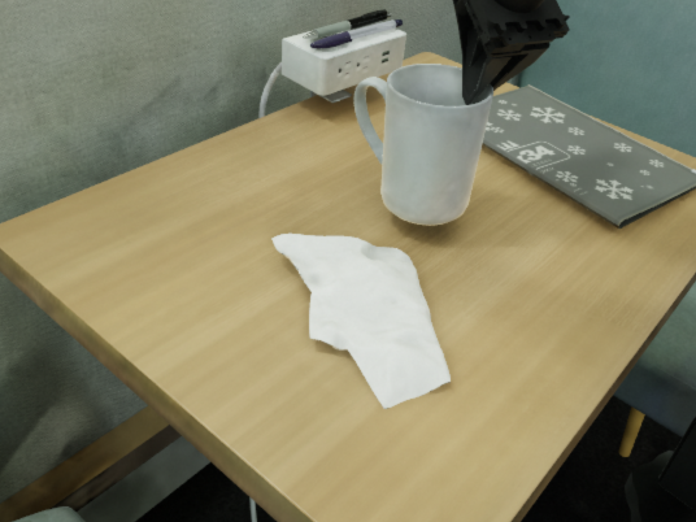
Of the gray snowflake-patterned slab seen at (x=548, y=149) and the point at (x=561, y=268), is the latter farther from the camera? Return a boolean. false
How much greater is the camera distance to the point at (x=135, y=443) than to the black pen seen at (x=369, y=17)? 21.1 centimeters
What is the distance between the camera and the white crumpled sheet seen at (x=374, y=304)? 53.7 centimeters
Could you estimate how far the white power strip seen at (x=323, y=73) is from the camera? 74.8 centimeters
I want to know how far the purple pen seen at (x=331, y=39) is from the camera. 75.6 centimeters
